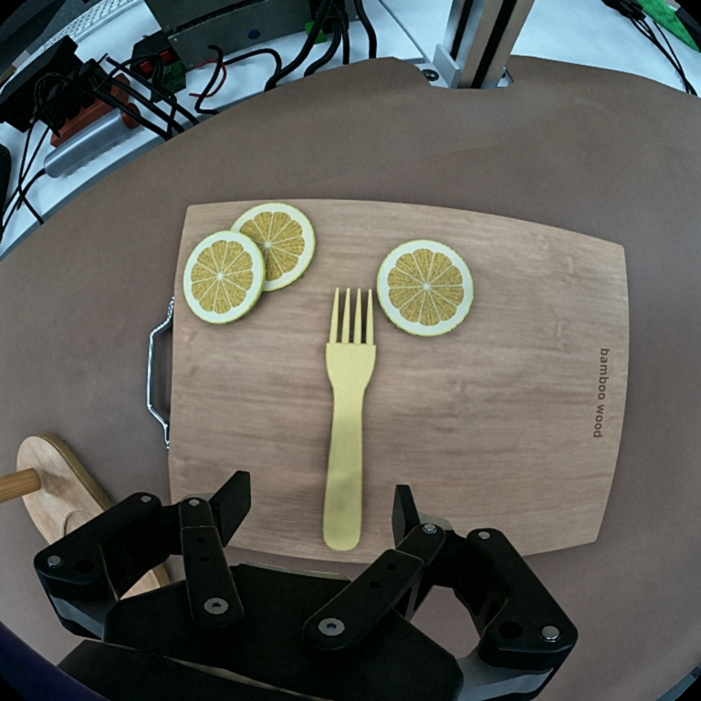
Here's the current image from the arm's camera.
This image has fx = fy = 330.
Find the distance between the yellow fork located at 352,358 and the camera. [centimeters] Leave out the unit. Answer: 18.5
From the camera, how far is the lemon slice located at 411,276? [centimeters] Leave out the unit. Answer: 18.5
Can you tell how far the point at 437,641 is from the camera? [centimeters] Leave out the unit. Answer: 20.1
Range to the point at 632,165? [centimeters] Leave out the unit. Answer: 20.1
